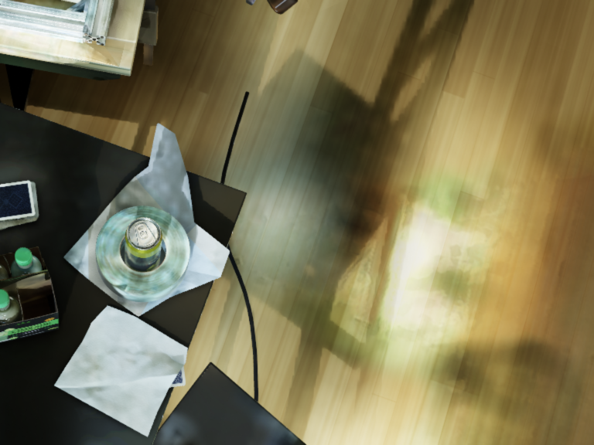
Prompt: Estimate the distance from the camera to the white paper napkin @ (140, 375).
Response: 6.8 ft

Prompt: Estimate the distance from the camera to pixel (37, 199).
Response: 7.1 ft

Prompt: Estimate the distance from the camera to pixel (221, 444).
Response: 7.8 ft

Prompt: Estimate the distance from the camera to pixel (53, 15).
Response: 7.2 ft

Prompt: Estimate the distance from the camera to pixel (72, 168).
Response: 7.2 ft

